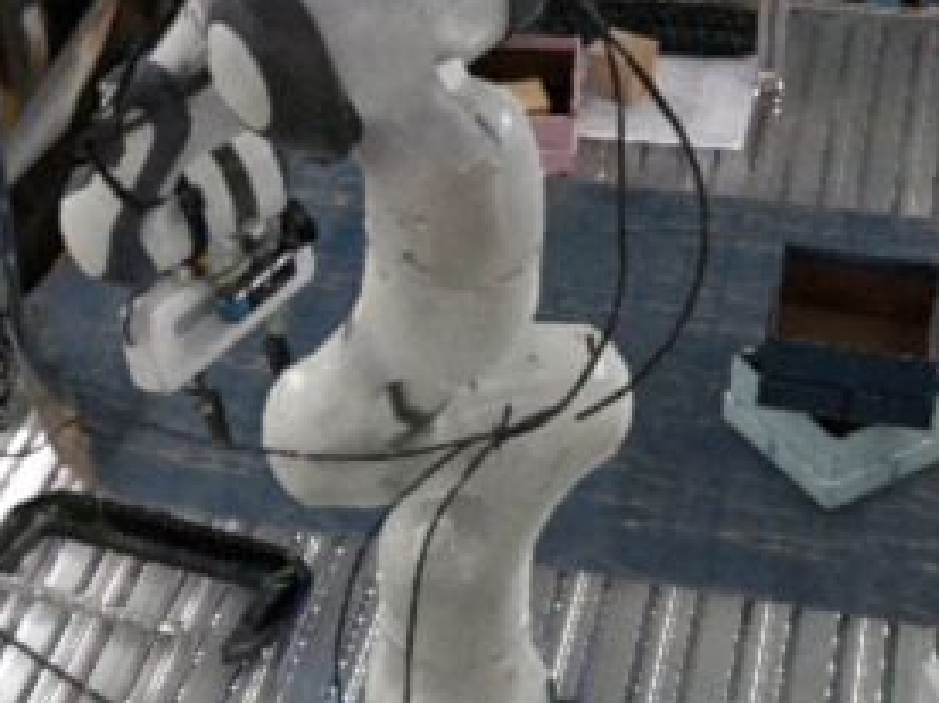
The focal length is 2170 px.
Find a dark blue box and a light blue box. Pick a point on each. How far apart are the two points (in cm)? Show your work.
Dark blue box: pixel (828, 305), depth ≈ 200.5 cm
Light blue box: pixel (848, 493), depth ≈ 190.9 cm
Gap across the image ≈ 16.1 cm
Depth gap = 200.5 − 190.9 = 9.6 cm
Straight-line distance = √(gap across the image² + depth gap²) = √(16.1² + 9.6²) = 18.7 cm
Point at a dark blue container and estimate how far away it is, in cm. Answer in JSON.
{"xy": [886, 407], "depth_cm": 187.3}
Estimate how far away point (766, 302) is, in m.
2.170
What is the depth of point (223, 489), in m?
1.969
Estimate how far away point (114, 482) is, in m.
1.981
